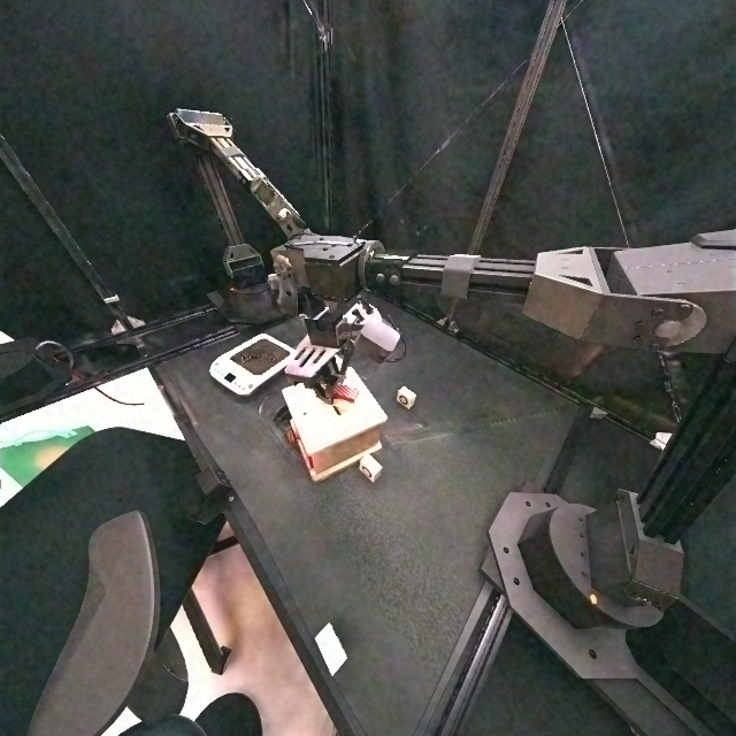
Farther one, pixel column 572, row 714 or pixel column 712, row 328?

That's pixel column 572, row 714.

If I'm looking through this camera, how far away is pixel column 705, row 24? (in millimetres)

Roughly 334mm.

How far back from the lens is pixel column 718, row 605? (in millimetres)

367mm, roughly.

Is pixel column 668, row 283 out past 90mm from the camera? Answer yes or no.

Yes

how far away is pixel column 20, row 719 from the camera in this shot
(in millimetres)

The depth is 382mm.

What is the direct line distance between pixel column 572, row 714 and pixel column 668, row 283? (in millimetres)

Looks like 486mm.

